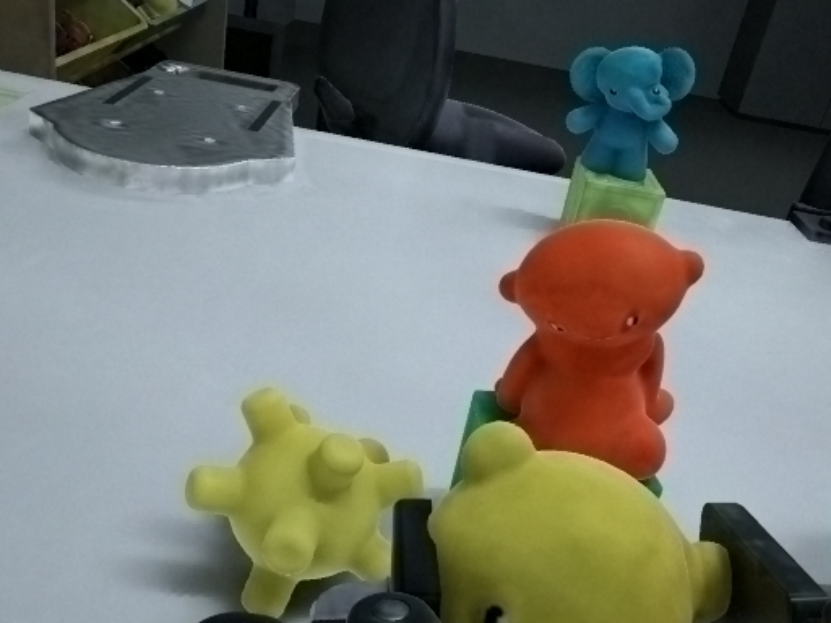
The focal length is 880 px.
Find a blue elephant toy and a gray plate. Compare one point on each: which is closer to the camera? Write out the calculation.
Blue elephant toy: pixel (632, 80), depth ≈ 55.7 cm
Gray plate: pixel (142, 117), depth ≈ 65.3 cm
Compare the depths: 55.7 < 65.3
Answer: blue elephant toy
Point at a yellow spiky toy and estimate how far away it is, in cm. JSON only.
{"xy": [315, 506], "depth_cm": 26.5}
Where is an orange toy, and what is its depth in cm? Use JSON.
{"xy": [598, 307], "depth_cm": 26.4}
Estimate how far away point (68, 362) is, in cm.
39.2
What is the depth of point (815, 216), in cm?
75.6
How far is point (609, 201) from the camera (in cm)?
58.9
